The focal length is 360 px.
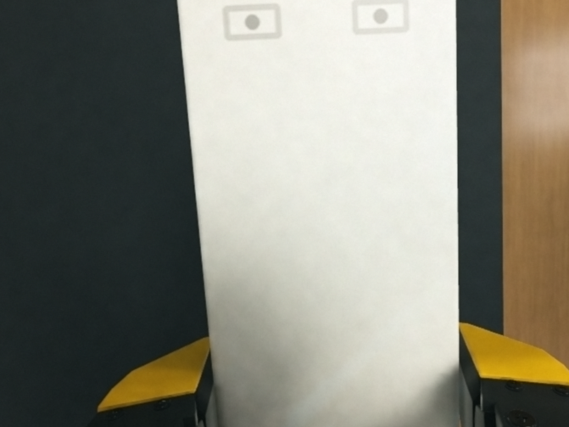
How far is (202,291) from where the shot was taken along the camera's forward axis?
1.362 feet

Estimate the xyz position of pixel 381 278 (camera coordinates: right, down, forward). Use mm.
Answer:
(23, 15, 83)

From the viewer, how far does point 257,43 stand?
0.255 feet

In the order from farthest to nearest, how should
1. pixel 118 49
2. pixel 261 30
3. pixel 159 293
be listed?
1. pixel 159 293
2. pixel 118 49
3. pixel 261 30

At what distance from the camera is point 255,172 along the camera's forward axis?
0.269 feet

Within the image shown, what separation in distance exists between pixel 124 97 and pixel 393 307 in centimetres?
38.7

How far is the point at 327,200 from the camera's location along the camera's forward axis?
0.081 meters

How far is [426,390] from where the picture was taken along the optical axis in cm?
8.6

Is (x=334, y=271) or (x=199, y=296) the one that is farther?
(x=199, y=296)

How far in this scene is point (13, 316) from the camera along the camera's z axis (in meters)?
0.445

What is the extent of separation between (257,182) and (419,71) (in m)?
0.044

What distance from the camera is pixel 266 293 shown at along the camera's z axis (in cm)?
8.6

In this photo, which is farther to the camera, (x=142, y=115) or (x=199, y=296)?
(x=199, y=296)

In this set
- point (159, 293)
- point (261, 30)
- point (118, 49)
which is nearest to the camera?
point (261, 30)

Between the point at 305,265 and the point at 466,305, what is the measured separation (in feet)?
1.217

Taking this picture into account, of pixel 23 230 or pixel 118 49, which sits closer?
pixel 118 49

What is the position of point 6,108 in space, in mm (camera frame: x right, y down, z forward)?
(-284, -110, 406)

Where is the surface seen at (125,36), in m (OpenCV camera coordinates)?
(-0.159, -0.181, 0.380)

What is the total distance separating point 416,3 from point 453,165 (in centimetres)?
3.6

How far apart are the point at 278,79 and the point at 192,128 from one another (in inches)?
0.87

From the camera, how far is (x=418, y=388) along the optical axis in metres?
0.086

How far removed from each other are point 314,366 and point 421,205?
0.047 m

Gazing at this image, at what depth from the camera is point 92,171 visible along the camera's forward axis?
40.7 centimetres
